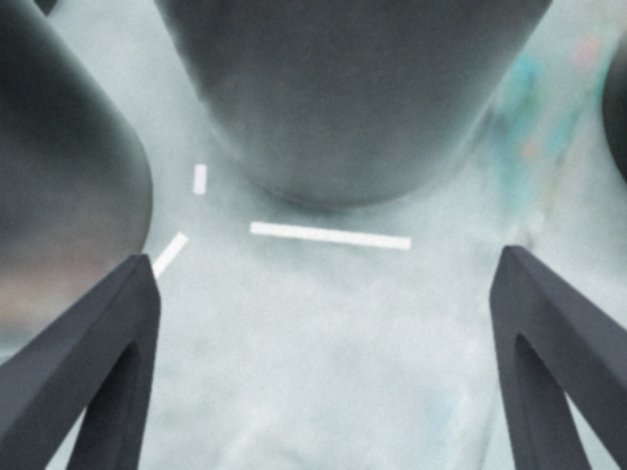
Q: How much is the distance from the surface at column 59, row 142 to the white rod near column 175, row 248? A rough figure will do.
A: Roughly 0.06 m.
Q: I'd like the distance from the camera to the white rod near column 175, row 248. A rough figure will do.
A: Roughly 0.18 m.
Q: Give me the difference in range between the surface at column 374, row 170 and the surface at column 413, row 13, the first being farther. A rough figure will do.
A: Roughly 0.07 m.
Q: Please tell me the depth of the surface at column 37, row 379 as seen from the camera. A rough figure will do.
A: Roughly 0.07 m.
Q: Camera distance of the surface at column 30, row 265? A rough figure will do.
A: Roughly 0.13 m.
Q: From the viewpoint of this shot, is the surface at column 59, row 142 under 0.077 m away? Yes or no?
A: No.
Q: From the camera, how far is the surface at column 532, row 329? A rough figure will do.
A: Roughly 0.09 m.
Q: Quick one: depth of the surface at column 328, row 197? A rough figure will do.
A: Roughly 0.17 m.
